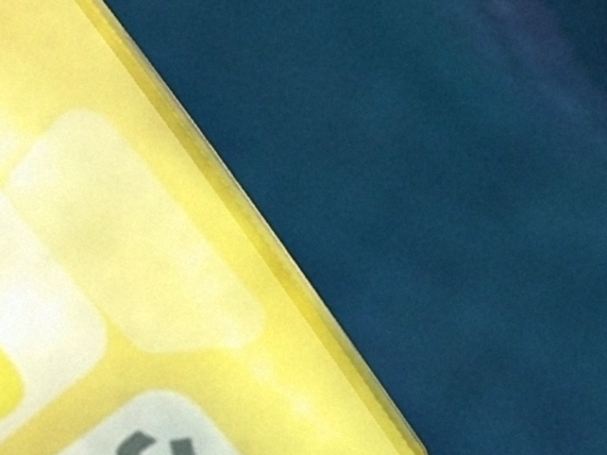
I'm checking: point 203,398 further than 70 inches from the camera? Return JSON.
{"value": false}
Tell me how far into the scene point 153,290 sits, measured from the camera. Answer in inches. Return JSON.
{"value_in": 31}
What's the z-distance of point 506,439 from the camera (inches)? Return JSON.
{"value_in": 34}
